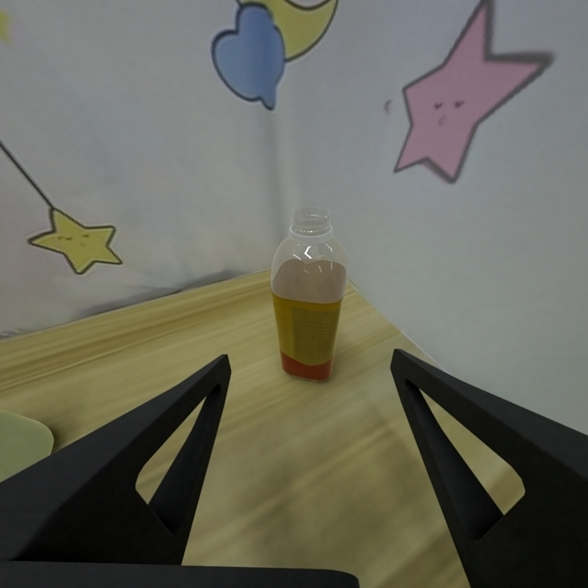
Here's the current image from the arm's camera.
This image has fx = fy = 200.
Looking at this photo, what's the depth of pixel <580, 565>? I need it in centimetres. Digits only. 3.7
The tea bottle seen at <306, 337> vs pixel <412, 421>, which is nearer the lens? pixel <412, 421>
Not the pixel distance, the real one: how far is the tea bottle seen at <306, 337> from pixel <10, 565>? I need it in centimetres. Digits only. 14.8
From the camera, how far is pixel <321, 510>? I need it in centimetres. Digits only. 14.7
Give me the range from the camera to pixel <358, 337>. I need it in centimetres. Digits only. 26.2
